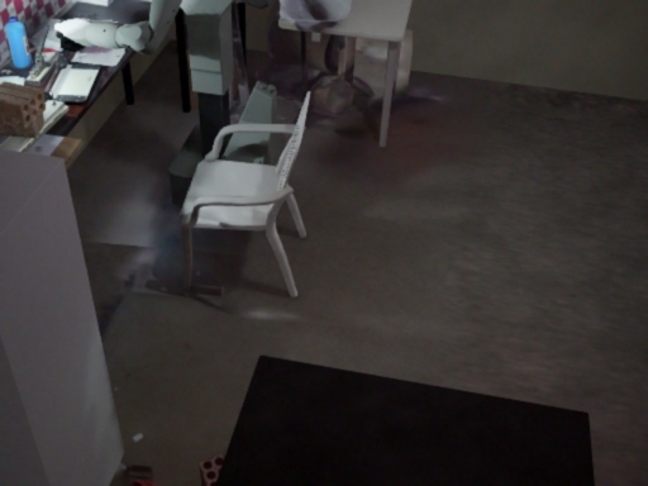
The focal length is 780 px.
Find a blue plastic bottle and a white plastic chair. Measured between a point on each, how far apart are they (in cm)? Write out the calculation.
Blue plastic bottle: pixel (13, 29), depth: about 330.7 cm
White plastic chair: pixel (222, 208), depth: about 339.2 cm
Gap across the image: about 115.5 cm
Depth gap = 339.2 - 330.7 = 8.5 cm
Straight-line distance = sqrt(gap across the image^2 + depth gap^2) = sqrt(115.5^2 + 8.5^2) = 115.8 cm
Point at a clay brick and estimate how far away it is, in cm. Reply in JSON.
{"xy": [14, 103], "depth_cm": 271.1}
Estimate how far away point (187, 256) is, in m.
3.400
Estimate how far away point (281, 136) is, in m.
4.027
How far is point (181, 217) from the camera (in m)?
3.335
